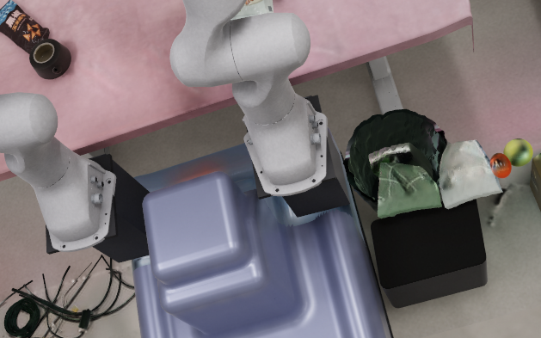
straight-line distance the black container seen at <45, 59> to the surface at <449, 159>	1.06 m
line length the surface at <170, 214> to the surface at <396, 207>	0.63 m
the surface at <301, 163> z-depth	1.55 m
the black container seen at <45, 59> depth value	1.93 m
the surface at <343, 230> distance from the surface at <83, 190>	0.65 m
depth at the surface at <343, 230>	1.91 m
measured depth of the surface at <340, 251>	1.88 m
depth at the surface at <170, 214>	1.63 m
